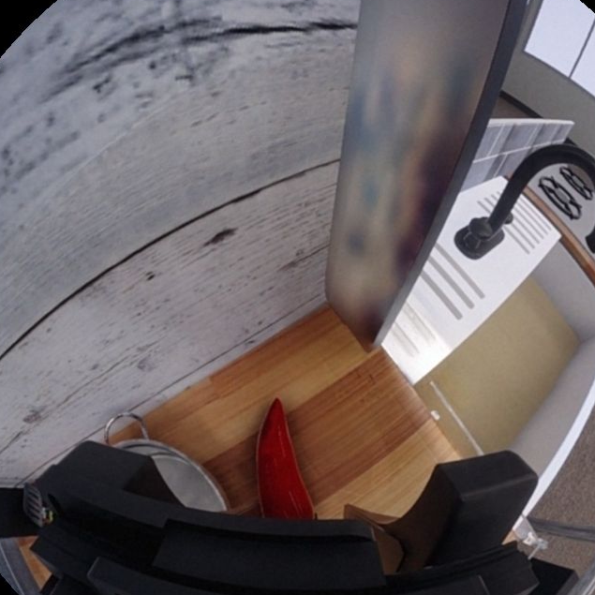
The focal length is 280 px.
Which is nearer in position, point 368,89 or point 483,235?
point 368,89

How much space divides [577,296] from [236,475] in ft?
1.516

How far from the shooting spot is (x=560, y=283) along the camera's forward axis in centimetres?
28.0

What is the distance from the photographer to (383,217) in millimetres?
104

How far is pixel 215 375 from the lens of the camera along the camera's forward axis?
0.180 metres

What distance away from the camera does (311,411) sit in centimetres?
16.8

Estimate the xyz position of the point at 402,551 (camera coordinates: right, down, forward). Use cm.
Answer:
(2.4, 6.0, 4.4)

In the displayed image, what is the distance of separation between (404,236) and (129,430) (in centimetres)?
20.5

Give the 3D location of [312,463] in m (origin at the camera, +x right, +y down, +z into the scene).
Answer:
(0.008, 0.101, 0.152)

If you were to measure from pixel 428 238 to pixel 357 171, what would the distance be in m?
0.038

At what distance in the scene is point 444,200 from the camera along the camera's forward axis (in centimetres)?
7.7

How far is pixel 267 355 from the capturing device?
18.6cm

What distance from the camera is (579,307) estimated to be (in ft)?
0.849

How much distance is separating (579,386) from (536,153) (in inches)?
10.28

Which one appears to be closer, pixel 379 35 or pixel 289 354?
pixel 379 35

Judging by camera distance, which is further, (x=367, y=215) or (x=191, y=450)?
(x=191, y=450)

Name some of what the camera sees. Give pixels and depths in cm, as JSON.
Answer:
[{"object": "red pepper", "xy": [276, 467], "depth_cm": 13.1}]

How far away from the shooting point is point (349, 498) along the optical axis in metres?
0.139
